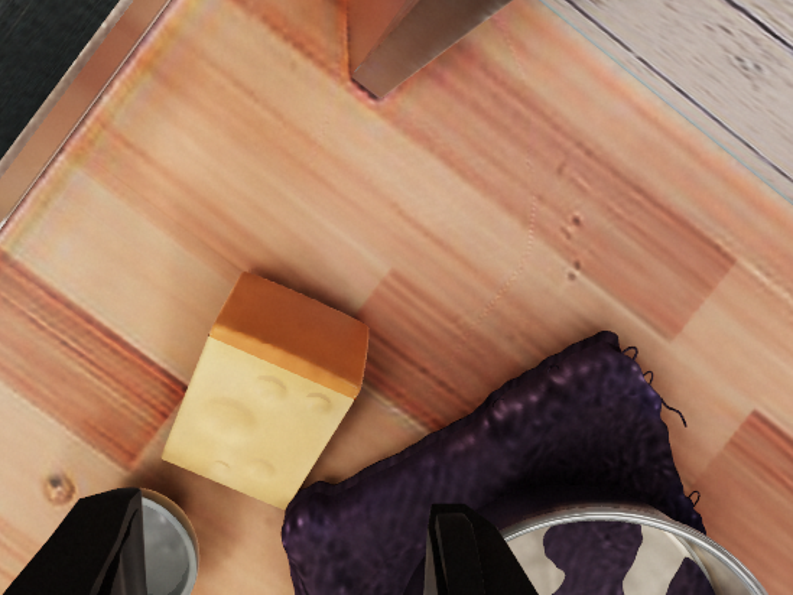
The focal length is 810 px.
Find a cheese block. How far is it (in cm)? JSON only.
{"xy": [257, 423], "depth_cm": 20.7}
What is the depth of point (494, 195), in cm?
22.2
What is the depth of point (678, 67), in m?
0.196
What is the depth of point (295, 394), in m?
0.197
